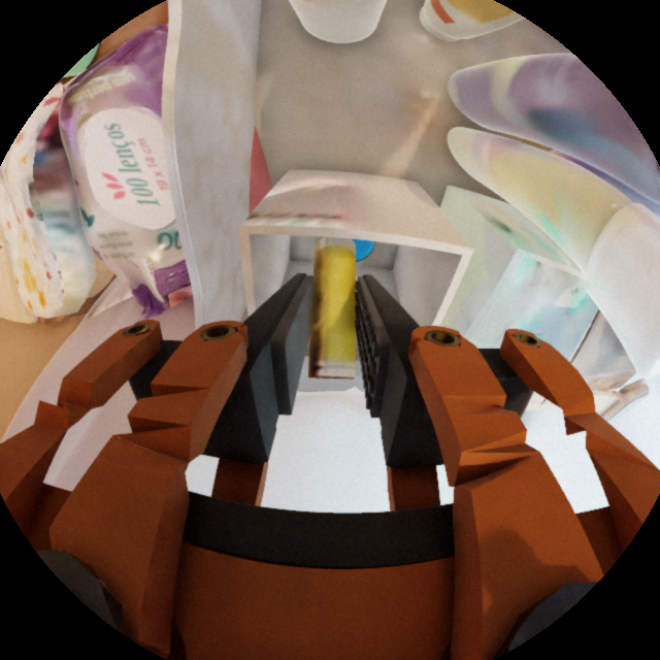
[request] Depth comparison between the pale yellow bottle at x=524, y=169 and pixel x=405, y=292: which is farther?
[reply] pixel x=405, y=292
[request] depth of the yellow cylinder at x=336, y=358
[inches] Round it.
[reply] 4
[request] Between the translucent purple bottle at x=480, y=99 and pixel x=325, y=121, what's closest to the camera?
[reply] translucent purple bottle at x=480, y=99
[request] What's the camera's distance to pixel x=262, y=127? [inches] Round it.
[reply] 4
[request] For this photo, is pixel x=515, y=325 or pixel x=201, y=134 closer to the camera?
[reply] pixel x=201, y=134
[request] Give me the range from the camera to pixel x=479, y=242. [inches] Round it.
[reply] 4
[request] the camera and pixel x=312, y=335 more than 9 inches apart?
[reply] no
